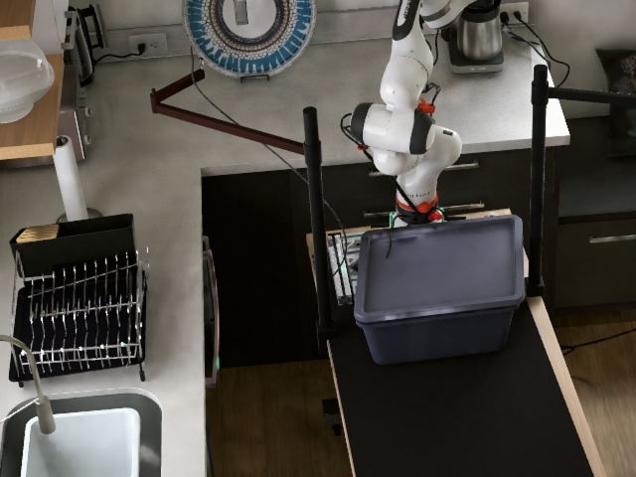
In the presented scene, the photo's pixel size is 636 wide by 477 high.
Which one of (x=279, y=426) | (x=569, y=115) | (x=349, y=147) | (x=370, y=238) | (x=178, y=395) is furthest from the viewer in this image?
(x=569, y=115)

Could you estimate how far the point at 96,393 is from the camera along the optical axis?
4228mm

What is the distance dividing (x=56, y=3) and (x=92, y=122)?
0.727m

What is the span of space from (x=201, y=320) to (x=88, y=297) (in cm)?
30.4

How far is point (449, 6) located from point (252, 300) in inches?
54.60

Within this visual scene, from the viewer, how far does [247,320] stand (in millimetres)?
5363

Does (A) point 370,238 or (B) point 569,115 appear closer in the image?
(A) point 370,238

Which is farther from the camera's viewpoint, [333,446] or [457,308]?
[333,446]

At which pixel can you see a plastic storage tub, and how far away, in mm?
[396, 349], 4357 mm

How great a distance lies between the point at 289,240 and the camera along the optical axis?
516.8 cm

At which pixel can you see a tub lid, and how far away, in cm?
[443,279], 436.2 cm

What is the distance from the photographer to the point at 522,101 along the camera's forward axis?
5112 millimetres

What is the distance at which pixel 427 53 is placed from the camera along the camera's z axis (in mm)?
4207

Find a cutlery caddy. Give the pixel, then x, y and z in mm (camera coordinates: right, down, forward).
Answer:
(114,233), at (-544, -15, 4427)

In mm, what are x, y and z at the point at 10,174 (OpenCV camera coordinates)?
(-926, -193, 4975)

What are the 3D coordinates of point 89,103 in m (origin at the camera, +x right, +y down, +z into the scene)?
(-0.724, -0.428, 5.247)

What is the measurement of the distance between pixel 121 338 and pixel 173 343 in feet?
0.463

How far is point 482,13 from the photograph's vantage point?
202.74 inches

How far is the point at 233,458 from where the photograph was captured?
5.261 m

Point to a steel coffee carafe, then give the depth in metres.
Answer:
[486,46], 5.200 metres

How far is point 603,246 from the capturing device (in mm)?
5441
